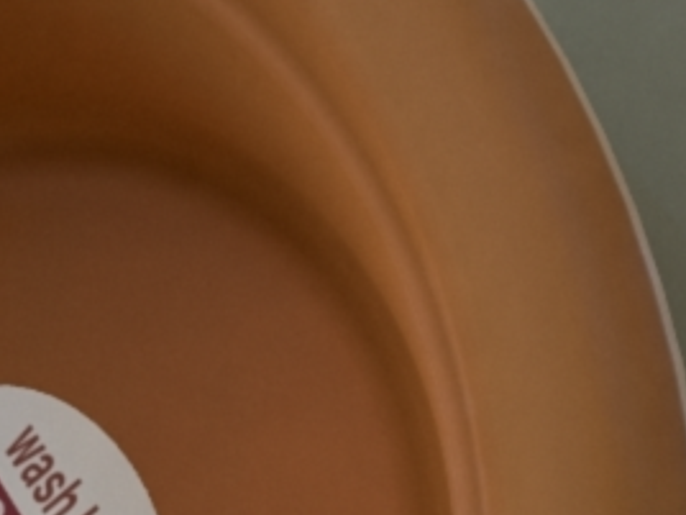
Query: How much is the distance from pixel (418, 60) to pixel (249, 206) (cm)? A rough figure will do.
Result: Approximately 13 centimeters.
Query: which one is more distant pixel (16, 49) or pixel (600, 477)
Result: The farther one is pixel (16, 49).
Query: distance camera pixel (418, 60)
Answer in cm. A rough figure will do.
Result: The depth is 16 centimeters.
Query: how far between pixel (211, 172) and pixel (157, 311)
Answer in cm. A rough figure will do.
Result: It's about 3 centimeters.
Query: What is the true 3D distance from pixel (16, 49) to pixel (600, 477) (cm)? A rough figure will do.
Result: Roughly 18 centimeters in a straight line.
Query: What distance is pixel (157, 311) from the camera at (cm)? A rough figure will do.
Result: It's 30 centimeters away.
